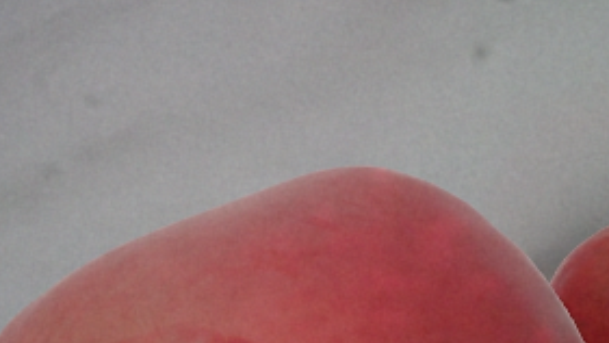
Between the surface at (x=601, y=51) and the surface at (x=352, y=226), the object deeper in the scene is the surface at (x=601, y=51).
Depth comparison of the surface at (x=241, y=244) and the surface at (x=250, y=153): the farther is the surface at (x=250, y=153).
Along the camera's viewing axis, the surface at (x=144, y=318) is 0.111 metres out.
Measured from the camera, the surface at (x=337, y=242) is 0.114 metres away.
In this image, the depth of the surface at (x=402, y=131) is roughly 0.247 metres.
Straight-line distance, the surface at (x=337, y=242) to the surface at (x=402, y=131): 0.135 metres.
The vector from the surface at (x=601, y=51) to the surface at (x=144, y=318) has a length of 0.148 metres.
